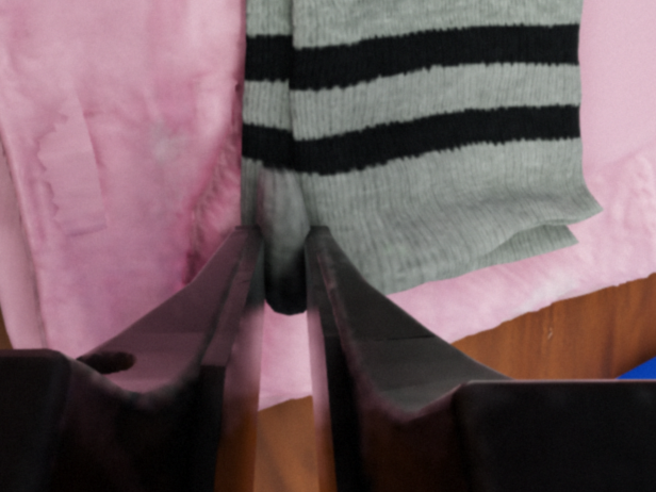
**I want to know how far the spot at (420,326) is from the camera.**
89 mm

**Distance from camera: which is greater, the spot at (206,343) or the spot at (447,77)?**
the spot at (447,77)

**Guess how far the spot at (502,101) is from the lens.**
164 mm

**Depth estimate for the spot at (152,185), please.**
138 mm

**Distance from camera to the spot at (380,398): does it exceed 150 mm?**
no

